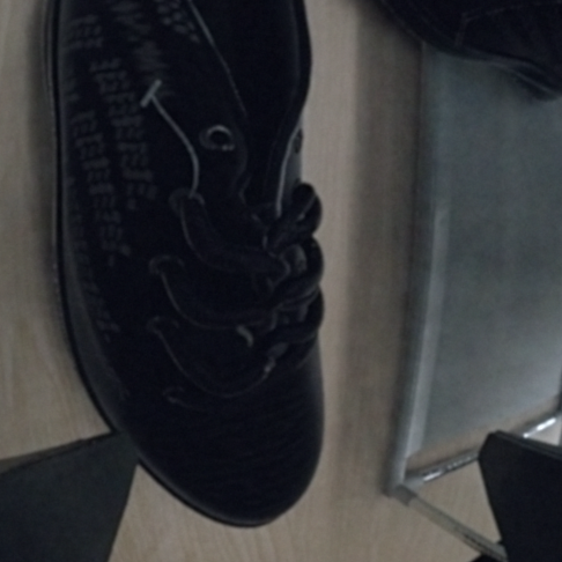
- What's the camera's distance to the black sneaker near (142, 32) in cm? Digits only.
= 9.4
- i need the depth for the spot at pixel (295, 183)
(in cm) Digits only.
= 10.9
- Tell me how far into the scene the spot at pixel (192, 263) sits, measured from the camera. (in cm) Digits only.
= 10.8
